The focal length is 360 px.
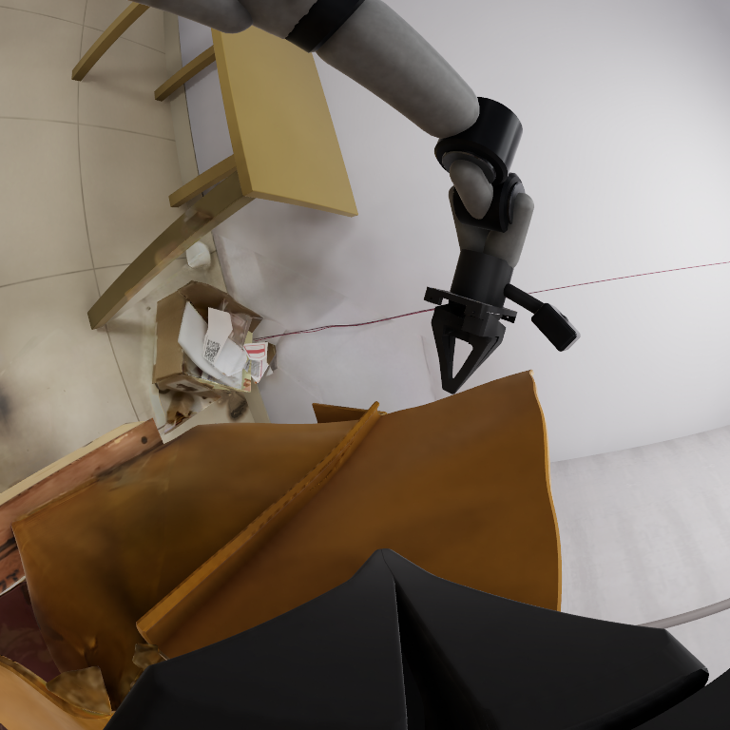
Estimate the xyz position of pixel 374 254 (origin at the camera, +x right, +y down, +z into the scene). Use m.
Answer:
(0.035, -0.390, 1.230)

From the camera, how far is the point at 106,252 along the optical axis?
3.334 ft

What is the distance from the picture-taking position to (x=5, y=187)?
0.615 meters

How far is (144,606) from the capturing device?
4.12 inches

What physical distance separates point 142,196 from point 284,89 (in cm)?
79.3

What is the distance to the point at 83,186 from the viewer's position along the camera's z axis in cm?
90.3

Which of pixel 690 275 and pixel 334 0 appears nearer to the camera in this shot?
pixel 334 0

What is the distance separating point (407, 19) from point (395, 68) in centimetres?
129.4

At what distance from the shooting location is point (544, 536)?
3.36 inches

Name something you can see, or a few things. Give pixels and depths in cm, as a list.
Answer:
- brown carton (185, 353): 102.6 cm
- white coded strip (221, 326): 121.5 cm
- white scrap card (236, 362): 129.0 cm

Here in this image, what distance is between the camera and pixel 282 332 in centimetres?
145.7

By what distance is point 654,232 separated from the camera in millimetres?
875

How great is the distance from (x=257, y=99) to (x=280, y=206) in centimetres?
63.3

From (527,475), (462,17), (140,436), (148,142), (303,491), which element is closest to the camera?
(527,475)

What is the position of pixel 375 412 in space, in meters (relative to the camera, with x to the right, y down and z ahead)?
(0.009, 0.039, 0.300)

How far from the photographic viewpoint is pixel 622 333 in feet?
3.363

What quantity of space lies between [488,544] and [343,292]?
4.164 feet

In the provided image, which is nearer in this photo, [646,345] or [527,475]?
[527,475]
